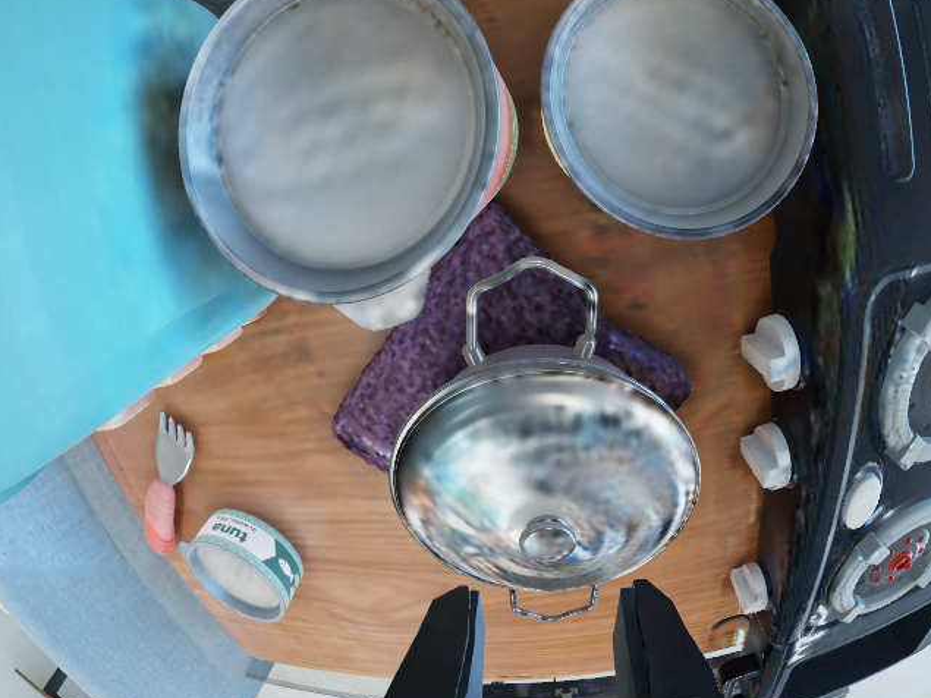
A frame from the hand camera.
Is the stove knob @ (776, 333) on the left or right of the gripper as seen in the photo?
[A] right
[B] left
[A] right
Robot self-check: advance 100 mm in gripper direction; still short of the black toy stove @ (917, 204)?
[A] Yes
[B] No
[B] No
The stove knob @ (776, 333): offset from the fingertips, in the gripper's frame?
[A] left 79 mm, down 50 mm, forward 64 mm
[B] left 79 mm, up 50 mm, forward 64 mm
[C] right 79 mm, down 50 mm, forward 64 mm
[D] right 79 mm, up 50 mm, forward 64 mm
[D] right 79 mm, up 50 mm, forward 64 mm
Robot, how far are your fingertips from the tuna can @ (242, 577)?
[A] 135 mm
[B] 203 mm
[B] 203 mm
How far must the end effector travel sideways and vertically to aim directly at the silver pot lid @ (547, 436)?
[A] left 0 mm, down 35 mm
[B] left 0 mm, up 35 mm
[B] left 0 mm, up 35 mm
